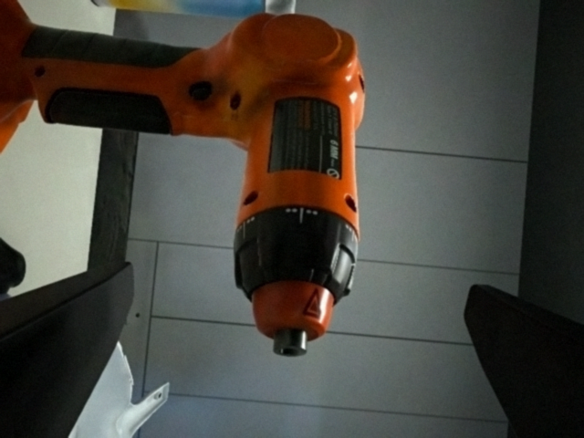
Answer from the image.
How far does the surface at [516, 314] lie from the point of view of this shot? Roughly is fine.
4 inches

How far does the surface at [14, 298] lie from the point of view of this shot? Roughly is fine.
3 inches

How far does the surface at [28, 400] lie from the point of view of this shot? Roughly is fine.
3 inches

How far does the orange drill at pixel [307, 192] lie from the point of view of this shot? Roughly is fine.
6 inches

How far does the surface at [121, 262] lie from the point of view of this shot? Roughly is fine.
4 inches

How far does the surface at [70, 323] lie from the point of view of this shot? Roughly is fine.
3 inches

